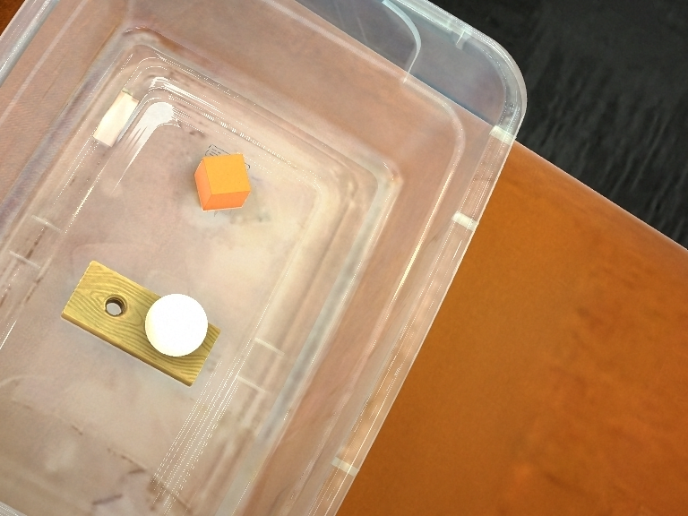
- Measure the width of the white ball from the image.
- 0.1 ft
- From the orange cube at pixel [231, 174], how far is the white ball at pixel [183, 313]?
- 0.4 ft
